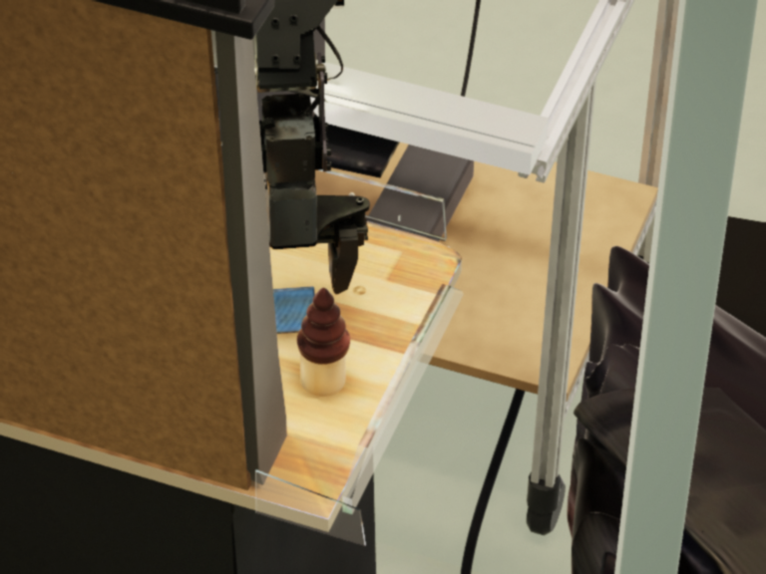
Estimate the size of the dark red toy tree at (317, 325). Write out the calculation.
Physical span: about 3.9 cm
Opposite edges: (309, 305), (332, 362)
Span in pixels = sqrt((332 - 309)^2 + (362 - 305)^2) = 61 px
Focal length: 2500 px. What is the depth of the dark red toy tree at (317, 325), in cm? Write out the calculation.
Distance = focal length * physical span / span in pixels = 2500 * 3.9 / 61 = 159.8 cm
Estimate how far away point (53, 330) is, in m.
1.48
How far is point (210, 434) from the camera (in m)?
1.49
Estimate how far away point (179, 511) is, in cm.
155.4
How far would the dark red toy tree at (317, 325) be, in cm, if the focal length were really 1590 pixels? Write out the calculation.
Distance = focal length * physical span / span in pixels = 1590 * 3.9 / 61 = 101.7 cm
